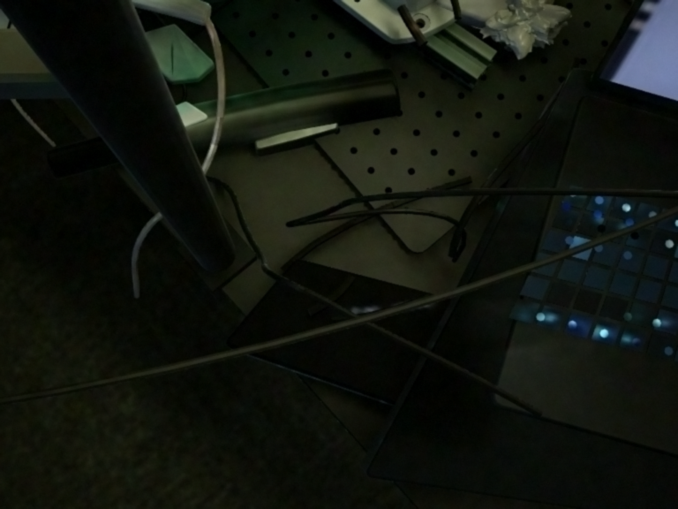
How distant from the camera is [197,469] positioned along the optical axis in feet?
5.237

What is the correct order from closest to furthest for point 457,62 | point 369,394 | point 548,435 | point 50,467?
point 548,435 → point 369,394 → point 457,62 → point 50,467

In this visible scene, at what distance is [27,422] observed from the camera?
1601 millimetres

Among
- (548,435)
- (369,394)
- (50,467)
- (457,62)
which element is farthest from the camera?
(50,467)

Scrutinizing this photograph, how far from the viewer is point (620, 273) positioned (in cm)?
65.6

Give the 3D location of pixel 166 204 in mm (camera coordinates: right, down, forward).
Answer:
(-90, -26, 462)

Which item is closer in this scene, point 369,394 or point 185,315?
point 369,394

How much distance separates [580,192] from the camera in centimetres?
47.7

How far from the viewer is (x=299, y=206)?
77.2cm

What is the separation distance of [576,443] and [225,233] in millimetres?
292

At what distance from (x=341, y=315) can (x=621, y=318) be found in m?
0.215

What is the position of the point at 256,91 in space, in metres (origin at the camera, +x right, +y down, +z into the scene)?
(-0.070, -0.139, 0.758)

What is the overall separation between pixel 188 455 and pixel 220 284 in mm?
932

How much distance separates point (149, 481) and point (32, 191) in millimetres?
580

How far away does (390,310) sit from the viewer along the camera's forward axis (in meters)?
0.415

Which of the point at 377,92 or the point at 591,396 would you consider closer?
the point at 591,396

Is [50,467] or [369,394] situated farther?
[50,467]

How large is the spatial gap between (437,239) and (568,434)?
20.2 centimetres

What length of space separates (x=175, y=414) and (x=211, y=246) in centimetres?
105.7

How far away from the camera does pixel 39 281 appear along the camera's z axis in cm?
164.4

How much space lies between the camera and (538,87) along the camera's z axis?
78.2 centimetres

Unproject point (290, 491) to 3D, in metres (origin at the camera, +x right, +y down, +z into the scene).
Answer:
(-0.086, 0.425, 1.595)

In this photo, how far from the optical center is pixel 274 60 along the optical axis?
78.2 cm
